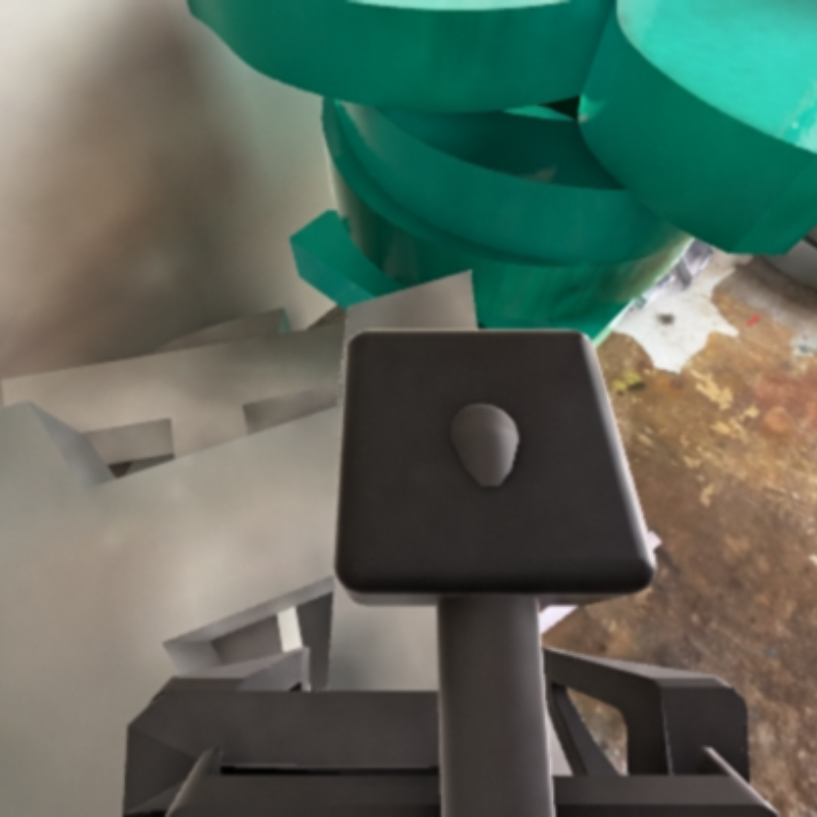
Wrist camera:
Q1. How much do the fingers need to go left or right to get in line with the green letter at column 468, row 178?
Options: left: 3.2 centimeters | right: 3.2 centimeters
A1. right: 3.2 centimeters

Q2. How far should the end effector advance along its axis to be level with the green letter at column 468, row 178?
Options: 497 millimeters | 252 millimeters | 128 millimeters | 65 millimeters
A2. 65 millimeters

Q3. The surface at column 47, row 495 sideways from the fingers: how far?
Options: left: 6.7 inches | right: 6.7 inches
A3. left: 6.7 inches

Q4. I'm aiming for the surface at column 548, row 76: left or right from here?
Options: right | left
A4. right

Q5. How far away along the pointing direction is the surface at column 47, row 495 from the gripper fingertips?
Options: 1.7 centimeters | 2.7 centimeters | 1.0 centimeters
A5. 2.7 centimeters

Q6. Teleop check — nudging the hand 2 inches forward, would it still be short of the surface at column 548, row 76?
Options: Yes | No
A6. Yes

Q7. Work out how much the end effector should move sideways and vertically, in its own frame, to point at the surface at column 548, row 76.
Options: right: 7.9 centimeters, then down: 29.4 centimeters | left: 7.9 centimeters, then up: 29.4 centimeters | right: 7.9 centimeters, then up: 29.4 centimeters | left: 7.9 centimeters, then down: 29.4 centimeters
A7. right: 7.9 centimeters, then up: 29.4 centimeters

